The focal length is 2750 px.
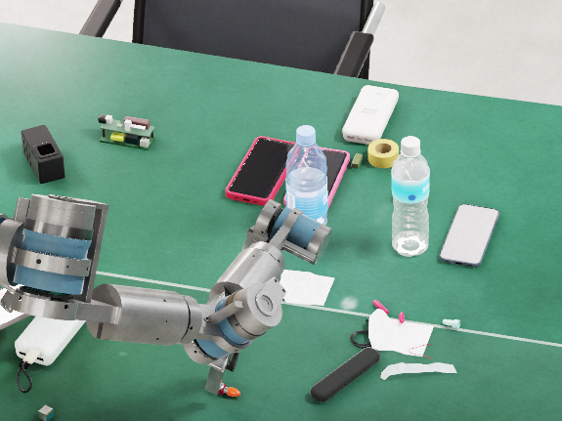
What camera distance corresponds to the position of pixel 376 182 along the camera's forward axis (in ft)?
15.45

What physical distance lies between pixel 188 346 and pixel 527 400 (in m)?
0.72

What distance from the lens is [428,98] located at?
16.046 feet

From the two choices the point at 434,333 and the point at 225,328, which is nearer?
the point at 225,328

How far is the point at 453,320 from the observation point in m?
4.40

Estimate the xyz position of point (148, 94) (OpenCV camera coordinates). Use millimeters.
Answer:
(-238, -208, 4925)

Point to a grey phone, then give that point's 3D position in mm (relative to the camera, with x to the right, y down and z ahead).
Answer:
(474, 240), at (321, 50, 4565)

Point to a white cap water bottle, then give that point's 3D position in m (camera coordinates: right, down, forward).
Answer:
(403, 182), at (0.198, -0.046, 4.448)

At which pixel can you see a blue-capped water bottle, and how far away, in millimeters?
[299, 180], 4530 millimeters

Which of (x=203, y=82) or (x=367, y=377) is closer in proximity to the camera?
(x=367, y=377)

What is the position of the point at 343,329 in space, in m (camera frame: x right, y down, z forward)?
(0.100, 0.192, 4.417)

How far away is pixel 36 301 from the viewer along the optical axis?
11.439 feet

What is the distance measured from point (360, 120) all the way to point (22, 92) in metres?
0.62

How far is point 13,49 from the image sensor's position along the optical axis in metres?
5.04

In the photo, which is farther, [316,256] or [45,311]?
[316,256]

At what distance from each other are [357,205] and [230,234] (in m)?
0.23

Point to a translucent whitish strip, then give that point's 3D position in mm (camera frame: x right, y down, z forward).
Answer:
(440,367), at (251, 248, 4330)

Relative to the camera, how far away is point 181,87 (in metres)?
4.94

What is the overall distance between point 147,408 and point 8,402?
219 mm

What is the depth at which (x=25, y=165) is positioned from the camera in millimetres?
4774

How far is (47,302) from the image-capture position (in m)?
3.49
